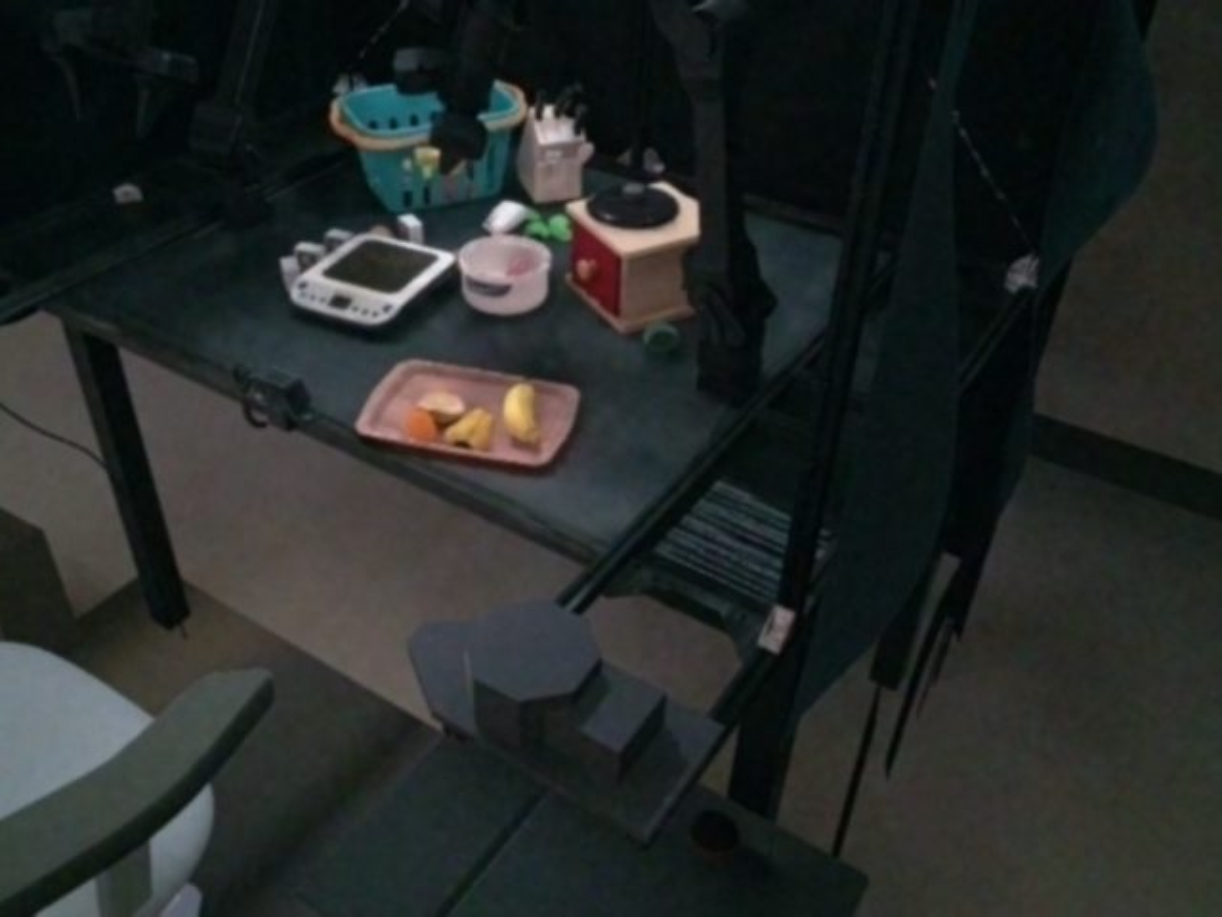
> Give me the depth of the yellow banana at (520, 419). Round it. Tell me briefly.
Maybe 4 feet.
> depth from camera for the black toy pot lid at (615, 207)
Round it. Tell me briefly.
The black toy pot lid at (615, 207) sits about 4 feet away.
> Could a parallel gripper set to 0.2 feet close around the pot at (524, 289)? (yes/no)
no
> Work out which of the white induction cooker at (340, 289) and the knife block at (543, 182) is closer to the camera. Tell me briefly.
I'd say the white induction cooker.
